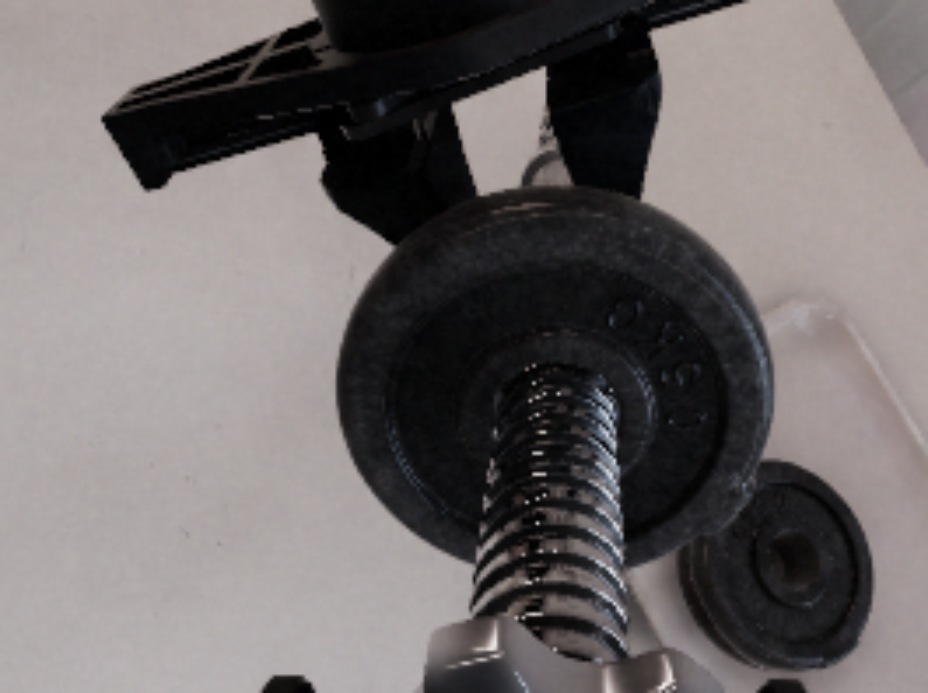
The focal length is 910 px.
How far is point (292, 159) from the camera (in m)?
0.422
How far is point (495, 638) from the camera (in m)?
0.099
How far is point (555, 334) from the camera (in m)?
0.180
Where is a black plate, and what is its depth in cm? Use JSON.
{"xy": [432, 365], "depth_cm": 18.5}
